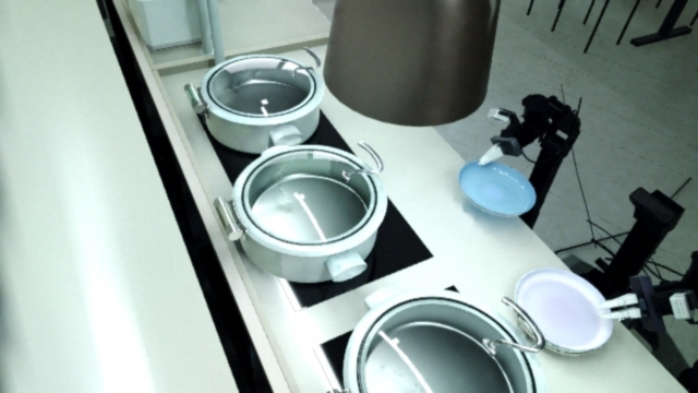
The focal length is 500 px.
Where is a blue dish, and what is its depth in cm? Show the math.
Pixel: (484, 181)
Edges: (458, 173), (534, 203)
Apparent span = √((534 − 458)² + (203 − 173)²) = 82 px
Actual span ≈ 19.5 cm
Depth = focal length × actual span ÷ apparent span = 500 × 19.5 ÷ 82 = 118.9 cm
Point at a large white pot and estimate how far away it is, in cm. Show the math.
Pixel: (237, 98)
Edges: (194, 112), (323, 94)
Apparent span = √((323 − 194)² + (112 − 94)²) = 130 px
Actual span ≈ 34.2 cm
Depth = focal length × actual span ÷ apparent span = 500 × 34.2 ÷ 130 = 131.5 cm
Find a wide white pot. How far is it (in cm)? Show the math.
Pixel: (274, 207)
Edges: (219, 218), (385, 209)
Apparent span = √((385 − 219)² + (218 − 209)²) = 166 px
Actual span ≈ 34.8 cm
Depth = focal length × actual span ÷ apparent span = 500 × 34.8 ÷ 166 = 104.8 cm
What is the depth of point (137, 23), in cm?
170.6
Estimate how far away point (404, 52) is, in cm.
43.5
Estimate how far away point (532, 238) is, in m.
1.220
